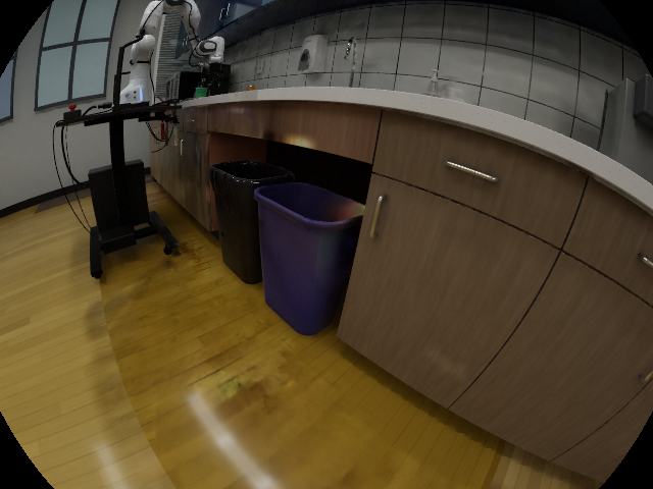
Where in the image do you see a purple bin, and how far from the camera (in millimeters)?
[298, 228], 717 millimeters

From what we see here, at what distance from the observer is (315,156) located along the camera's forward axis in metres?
1.18

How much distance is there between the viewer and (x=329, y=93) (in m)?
0.54

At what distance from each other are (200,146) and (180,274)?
0.69m

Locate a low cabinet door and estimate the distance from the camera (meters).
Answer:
[416, 264], 0.557 meters

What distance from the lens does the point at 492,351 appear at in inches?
18.34

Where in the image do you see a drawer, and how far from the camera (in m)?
[598,231], 0.263 m

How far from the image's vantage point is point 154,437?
0.45m

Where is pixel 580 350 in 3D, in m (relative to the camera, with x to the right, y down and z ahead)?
(0.544, 0.229, 0.309)

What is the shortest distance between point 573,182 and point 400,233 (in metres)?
0.40

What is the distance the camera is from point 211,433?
524mm

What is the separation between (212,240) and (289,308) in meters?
0.83

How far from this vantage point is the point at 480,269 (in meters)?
0.46

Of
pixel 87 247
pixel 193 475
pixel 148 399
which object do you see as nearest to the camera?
pixel 193 475

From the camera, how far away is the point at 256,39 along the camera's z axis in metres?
1.48

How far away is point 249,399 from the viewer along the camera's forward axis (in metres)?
0.65

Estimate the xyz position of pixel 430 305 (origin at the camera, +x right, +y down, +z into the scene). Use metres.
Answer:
(0.248, 0.145, 0.558)

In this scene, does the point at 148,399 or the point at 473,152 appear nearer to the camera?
the point at 473,152

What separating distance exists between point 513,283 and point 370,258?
0.35 meters

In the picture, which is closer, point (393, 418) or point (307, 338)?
point (393, 418)
